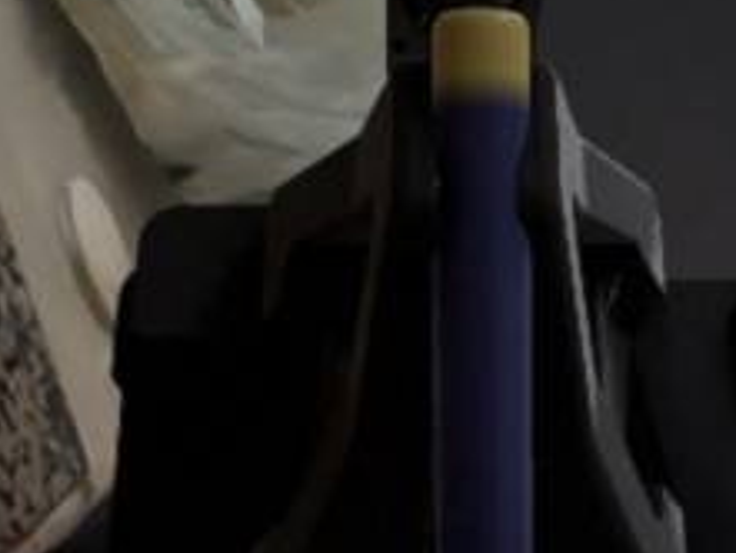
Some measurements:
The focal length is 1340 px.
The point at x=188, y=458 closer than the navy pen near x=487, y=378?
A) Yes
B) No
B
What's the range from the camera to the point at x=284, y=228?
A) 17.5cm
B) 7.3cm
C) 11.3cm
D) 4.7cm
A
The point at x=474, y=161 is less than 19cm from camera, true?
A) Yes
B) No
A
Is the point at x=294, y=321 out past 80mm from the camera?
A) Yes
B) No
A
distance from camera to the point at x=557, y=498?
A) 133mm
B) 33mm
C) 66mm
A
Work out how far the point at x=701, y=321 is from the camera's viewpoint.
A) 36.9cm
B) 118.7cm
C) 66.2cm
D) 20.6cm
D
